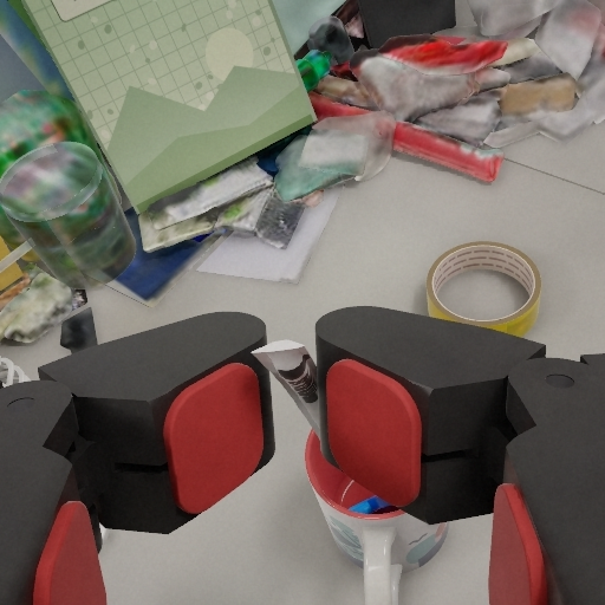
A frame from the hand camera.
**Question:** Could you figure out which of the grey crumpled wrapper at column 483, row 115 and the tape roll at column 441, row 267 is farther away?
[A] the grey crumpled wrapper
[B] the tape roll
**Answer:** [A]

**Question:** Report the depth value at the clear jar at column 56, row 212.
[A] 95.9 centimetres
[B] 57.1 centimetres
**Answer:** [B]

**Question:** What's the depth of the white paper wrapped straw at column 278, row 359 in this frame?
[A] 7.5 centimetres
[B] 16.4 centimetres
[C] 1.5 centimetres
[D] 3.4 centimetres
**Answer:** [B]

**Question:** Answer this for the image: the spot at column 487, row 314 closer to the camera than the tan flat rectangle at column 519, row 99?
[A] No
[B] Yes
**Answer:** [B]

**Question:** whats closer to the camera the spot at column 584, row 109 or the spot at column 409, row 420
[A] the spot at column 409, row 420
[B] the spot at column 584, row 109
**Answer:** [A]

**Question:** Can you tell me which is farther away, the spot at column 518, row 485 or the spot at column 436, row 291?
[A] the spot at column 436, row 291
[B] the spot at column 518, row 485
**Answer:** [A]

